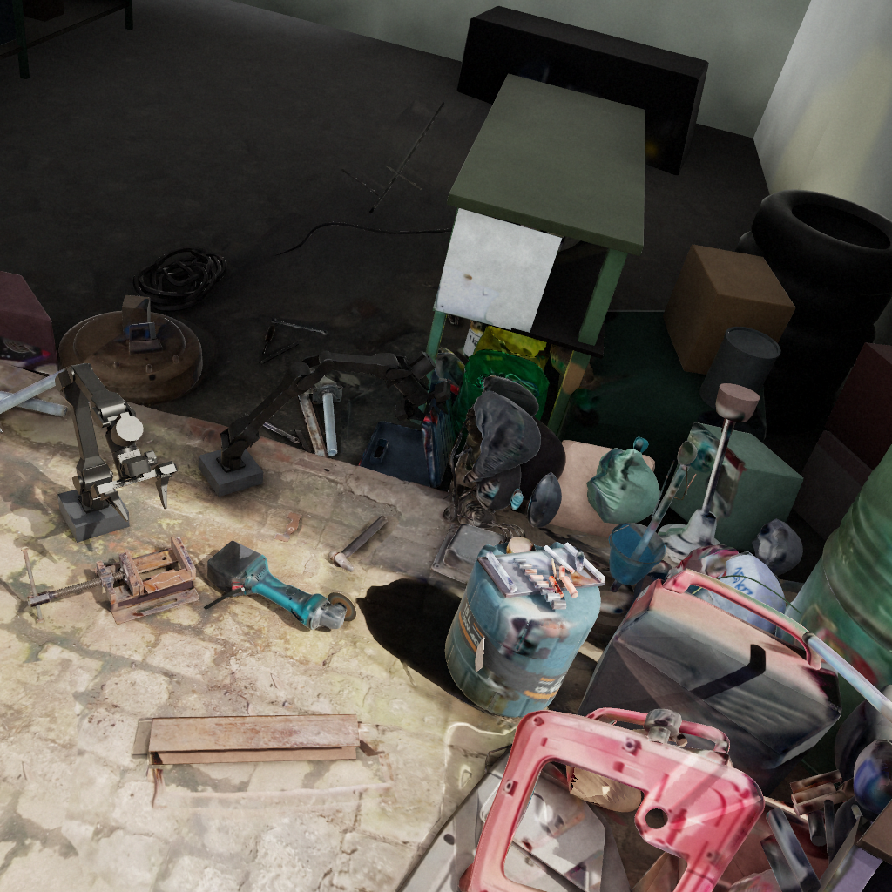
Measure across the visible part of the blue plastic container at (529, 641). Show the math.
True size ≈ 29.6 cm
Endpoints: (458, 607), (571, 662)
Size in pixels = √((571 − 458)² + (662 − 607)²) = 126 px
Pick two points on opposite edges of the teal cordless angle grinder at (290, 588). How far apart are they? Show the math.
True size ≈ 38.3 cm
Endpoints: (207, 572), (350, 600)
Size in pixels = √((350 − 207)² + (600 − 572)²) = 146 px
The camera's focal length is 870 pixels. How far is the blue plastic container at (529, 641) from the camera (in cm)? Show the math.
Depth = focal length × true size ÷ size in pixels = 870 × 29.6 ÷ 126 = 204.4 cm
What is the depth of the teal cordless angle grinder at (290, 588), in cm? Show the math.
Depth = focal length × true size ÷ size in pixels = 870 × 38.3 ÷ 146 = 228.2 cm
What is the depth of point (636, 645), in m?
1.916
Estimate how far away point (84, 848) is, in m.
1.730
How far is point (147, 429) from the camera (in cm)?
266.6
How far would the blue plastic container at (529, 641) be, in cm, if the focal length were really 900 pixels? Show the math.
Depth = focal length × true size ÷ size in pixels = 900 × 29.6 ÷ 126 = 211.4 cm
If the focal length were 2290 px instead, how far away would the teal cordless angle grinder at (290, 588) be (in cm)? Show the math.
Depth = focal length × true size ÷ size in pixels = 2290 × 38.3 ÷ 146 = 600.7 cm
